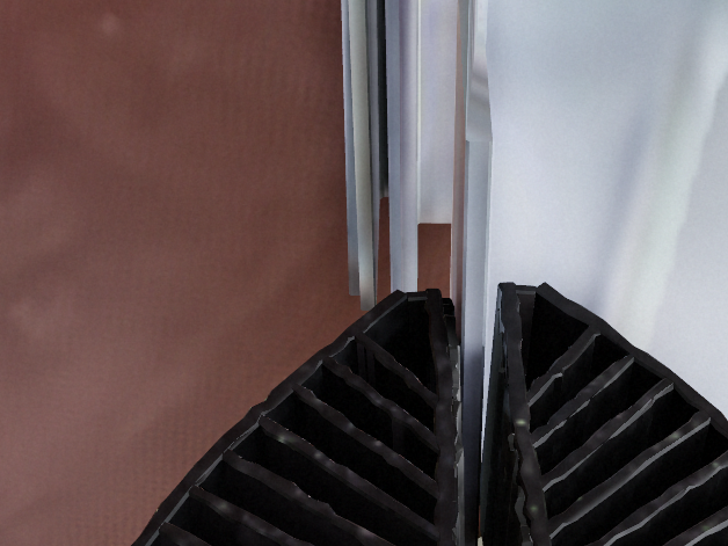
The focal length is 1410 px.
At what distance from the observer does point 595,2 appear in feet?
0.39

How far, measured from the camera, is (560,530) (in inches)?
3.83

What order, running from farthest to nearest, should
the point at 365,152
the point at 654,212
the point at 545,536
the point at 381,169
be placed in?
1. the point at 381,169
2. the point at 365,152
3. the point at 654,212
4. the point at 545,536

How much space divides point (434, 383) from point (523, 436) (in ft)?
0.04

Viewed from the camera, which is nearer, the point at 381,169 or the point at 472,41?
the point at 472,41

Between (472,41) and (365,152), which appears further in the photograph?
(365,152)

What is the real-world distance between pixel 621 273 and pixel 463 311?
0.03 meters

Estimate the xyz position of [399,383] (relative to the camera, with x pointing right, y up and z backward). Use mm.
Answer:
(3, -9, -109)

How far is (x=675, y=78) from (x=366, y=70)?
0.121ft

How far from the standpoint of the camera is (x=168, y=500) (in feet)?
0.32

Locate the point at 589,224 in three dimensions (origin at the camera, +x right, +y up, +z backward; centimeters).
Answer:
(2.1, 0.5, -13.3)

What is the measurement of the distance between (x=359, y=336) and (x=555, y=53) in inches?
1.22

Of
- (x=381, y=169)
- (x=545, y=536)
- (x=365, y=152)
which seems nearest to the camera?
(x=545, y=536)

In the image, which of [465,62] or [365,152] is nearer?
[465,62]

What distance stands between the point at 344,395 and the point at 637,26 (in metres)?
0.04

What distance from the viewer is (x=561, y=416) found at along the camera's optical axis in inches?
4.06

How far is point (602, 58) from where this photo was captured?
12.2 cm

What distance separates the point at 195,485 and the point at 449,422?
1.9 cm

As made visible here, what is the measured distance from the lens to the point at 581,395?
0.10 meters

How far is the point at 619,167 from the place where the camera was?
0.423 ft

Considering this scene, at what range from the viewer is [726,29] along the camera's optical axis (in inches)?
4.72

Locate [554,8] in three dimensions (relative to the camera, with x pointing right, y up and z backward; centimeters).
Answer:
(1.6, 2.2, -11.9)

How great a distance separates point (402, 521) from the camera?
0.10 meters
